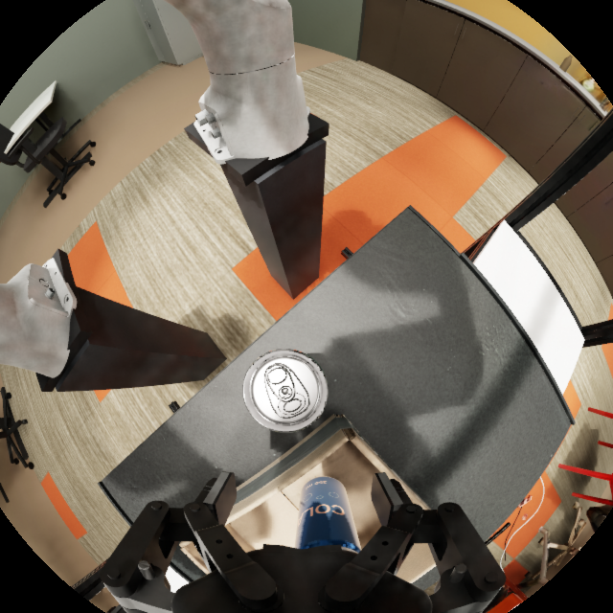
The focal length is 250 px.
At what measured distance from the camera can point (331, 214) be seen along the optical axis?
1.100 m

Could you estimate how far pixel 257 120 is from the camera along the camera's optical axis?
0.258 metres

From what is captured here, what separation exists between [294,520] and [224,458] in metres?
0.115

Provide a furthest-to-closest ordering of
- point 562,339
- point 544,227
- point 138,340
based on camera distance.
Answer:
point 544,227 > point 138,340 > point 562,339

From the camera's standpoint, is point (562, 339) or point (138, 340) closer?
point (562, 339)

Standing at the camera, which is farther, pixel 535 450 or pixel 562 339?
pixel 562 339

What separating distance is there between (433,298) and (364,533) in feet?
1.026

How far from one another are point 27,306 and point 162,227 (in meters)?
1.078

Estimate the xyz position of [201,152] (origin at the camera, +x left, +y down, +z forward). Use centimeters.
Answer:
(63.0, -92.3, 123.3)

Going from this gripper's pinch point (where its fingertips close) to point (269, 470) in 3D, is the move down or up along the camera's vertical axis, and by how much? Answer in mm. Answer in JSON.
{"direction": "down", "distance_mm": 57}

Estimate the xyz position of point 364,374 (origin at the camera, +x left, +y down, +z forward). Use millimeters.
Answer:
(-65, 76, 272)

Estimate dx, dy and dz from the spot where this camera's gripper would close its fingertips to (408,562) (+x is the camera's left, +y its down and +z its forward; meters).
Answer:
(-0.112, 0.165, 0.022)

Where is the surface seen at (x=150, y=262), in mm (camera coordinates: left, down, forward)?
(773, -216, 1078)

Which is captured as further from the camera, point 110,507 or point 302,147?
point 110,507

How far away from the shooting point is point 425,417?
258 millimetres

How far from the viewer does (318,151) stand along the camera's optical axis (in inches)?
14.36

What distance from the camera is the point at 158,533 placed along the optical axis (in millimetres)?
62

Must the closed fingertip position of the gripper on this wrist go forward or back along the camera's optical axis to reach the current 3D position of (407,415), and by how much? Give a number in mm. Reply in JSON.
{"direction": "forward", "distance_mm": 127}

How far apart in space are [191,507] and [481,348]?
343 mm

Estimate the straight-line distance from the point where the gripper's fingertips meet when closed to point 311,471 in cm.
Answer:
13.5

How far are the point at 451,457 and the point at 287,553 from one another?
0.280 m

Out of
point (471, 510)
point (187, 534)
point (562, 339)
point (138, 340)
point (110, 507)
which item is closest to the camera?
point (187, 534)

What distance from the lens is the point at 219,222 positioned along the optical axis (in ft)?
3.639

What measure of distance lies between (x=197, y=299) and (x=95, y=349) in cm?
73.9

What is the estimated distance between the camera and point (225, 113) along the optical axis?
243 millimetres

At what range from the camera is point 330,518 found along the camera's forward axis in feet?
0.498

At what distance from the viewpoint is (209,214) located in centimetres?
112.4
